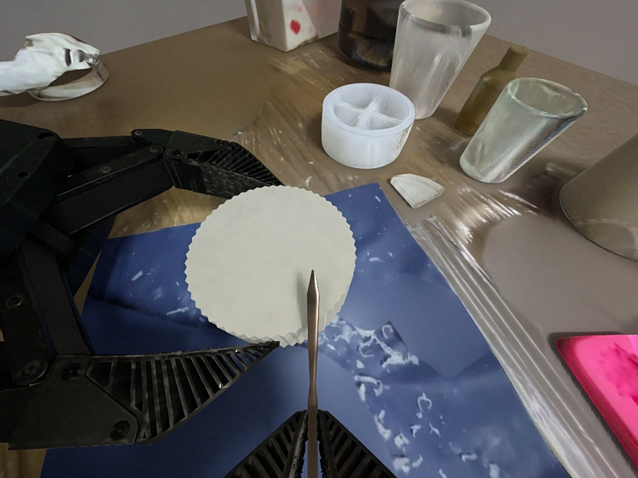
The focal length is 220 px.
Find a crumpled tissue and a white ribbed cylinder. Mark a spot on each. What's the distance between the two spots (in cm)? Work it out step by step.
Crumpled tissue: at (42, 54), depth ~ 27.5 cm
White ribbed cylinder: at (238, 244), depth ~ 11.3 cm
Offset in the image plane ~ 38.8 cm
Depth offset = 27.5 - 11.3 = 16.2 cm
Distance = sqrt(offset in the image plane**2 + depth offset**2) = sqrt(38.8**2 + 16.2**2) = 42.0 cm
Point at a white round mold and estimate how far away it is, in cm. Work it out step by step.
Position in the image: (369, 124)
Opposite edges: (321, 123), (411, 129)
Size in pixels = sqrt((411 - 321)**2 + (129 - 123)**2) = 90 px
Physical size ~ 8.6 cm
Depth = focal length * physical size / size in pixels = 220 * 8.6 / 90 = 21.0 cm
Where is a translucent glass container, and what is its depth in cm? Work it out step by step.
Position in the image: (511, 138)
Opposite edges: (496, 101), (538, 152)
Size in pixels = sqrt((538 - 496)**2 + (152 - 101)**2) = 66 px
Physical size ~ 5.5 cm
Depth = focal length * physical size / size in pixels = 220 * 5.5 / 66 = 18.3 cm
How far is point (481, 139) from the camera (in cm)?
19.8
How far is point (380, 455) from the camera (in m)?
0.118
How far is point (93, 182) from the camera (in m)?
0.106
